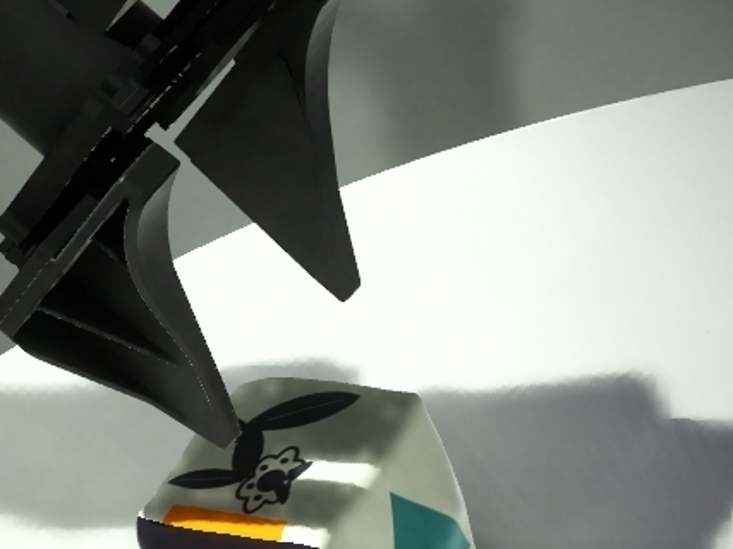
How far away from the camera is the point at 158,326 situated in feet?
3.36

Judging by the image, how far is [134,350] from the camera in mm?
1039

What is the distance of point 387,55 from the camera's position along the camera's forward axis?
2.10 metres

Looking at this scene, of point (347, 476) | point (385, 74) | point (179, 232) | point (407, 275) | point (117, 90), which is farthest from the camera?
point (179, 232)

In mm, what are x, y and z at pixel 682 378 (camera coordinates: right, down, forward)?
(115, 38, 1213)

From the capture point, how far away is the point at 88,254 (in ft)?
3.34

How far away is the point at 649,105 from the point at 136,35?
0.39 meters

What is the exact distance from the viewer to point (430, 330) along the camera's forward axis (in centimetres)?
126.8

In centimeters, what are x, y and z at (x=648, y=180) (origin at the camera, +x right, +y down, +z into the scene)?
(11.2, -3.7, 131.8)

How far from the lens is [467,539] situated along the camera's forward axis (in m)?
1.13

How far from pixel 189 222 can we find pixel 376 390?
122.3 centimetres

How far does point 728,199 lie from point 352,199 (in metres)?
0.16

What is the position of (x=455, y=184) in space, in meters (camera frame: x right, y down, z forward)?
(0.036, -0.036, 1.343)

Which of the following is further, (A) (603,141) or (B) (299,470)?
(A) (603,141)

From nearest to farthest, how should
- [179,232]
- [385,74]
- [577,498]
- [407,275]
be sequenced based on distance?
1. [577,498]
2. [407,275]
3. [385,74]
4. [179,232]

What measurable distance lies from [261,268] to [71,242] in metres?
0.34

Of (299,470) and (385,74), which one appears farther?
(385,74)

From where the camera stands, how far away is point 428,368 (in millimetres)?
1250

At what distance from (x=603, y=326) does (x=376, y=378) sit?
3.44 inches

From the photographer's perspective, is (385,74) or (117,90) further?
(385,74)

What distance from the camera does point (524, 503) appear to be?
117.5cm

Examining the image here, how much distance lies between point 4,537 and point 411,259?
202mm

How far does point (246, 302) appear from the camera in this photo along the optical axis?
1.31 metres
